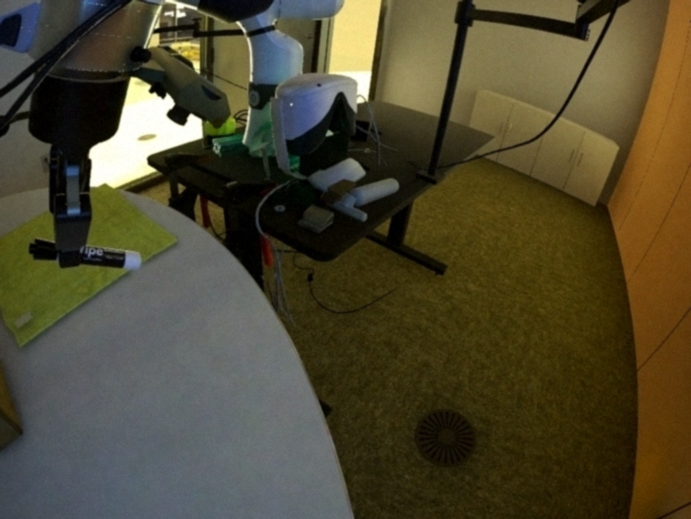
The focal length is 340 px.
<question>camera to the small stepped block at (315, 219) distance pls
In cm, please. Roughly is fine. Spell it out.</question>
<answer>fifty-three centimetres</answer>
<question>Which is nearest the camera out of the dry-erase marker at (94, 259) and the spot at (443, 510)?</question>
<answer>the dry-erase marker at (94, 259)</answer>
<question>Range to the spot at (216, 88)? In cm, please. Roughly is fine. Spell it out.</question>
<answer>twenty centimetres</answer>
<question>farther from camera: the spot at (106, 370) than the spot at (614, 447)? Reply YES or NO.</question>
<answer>NO</answer>
